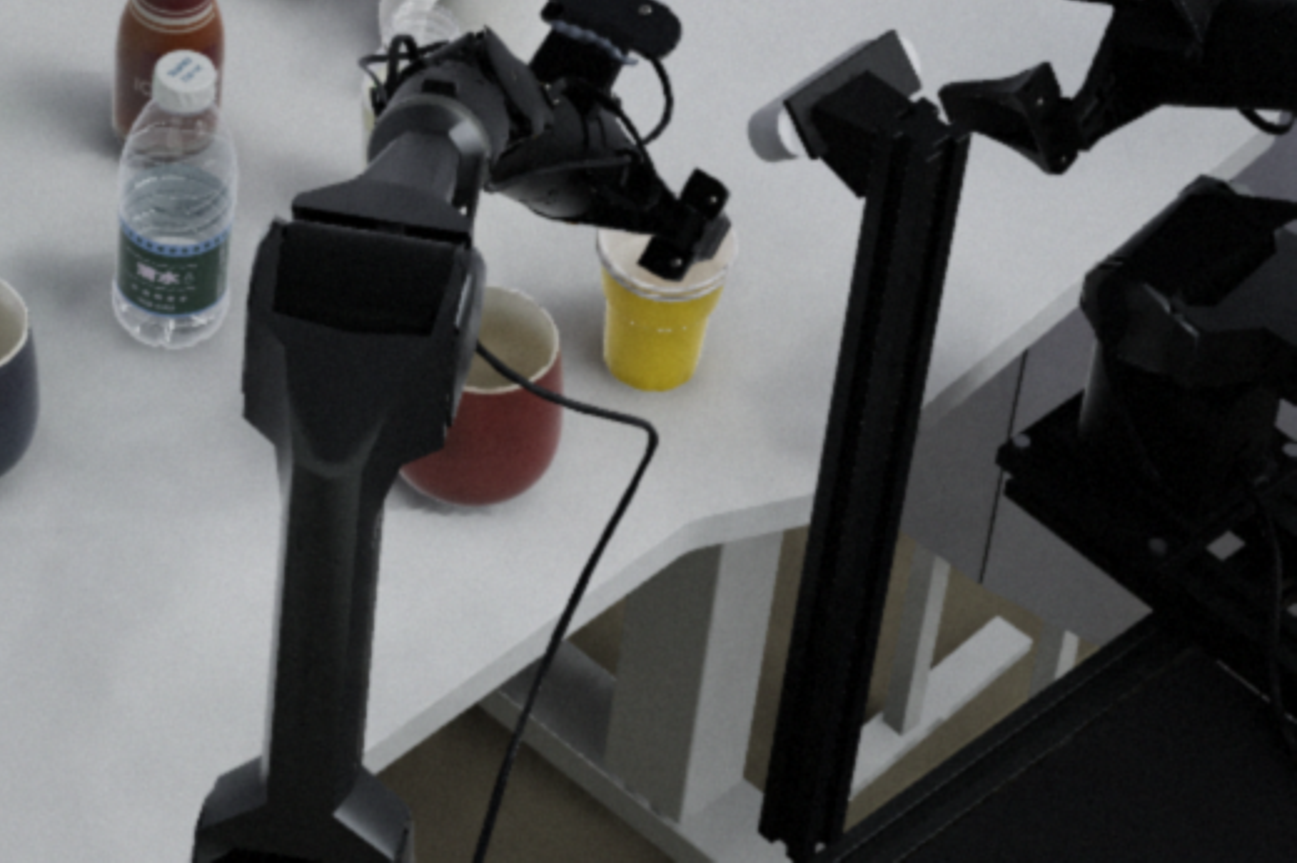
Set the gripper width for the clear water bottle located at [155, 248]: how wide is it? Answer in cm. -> About 6 cm
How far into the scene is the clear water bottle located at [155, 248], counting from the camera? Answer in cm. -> About 328 cm
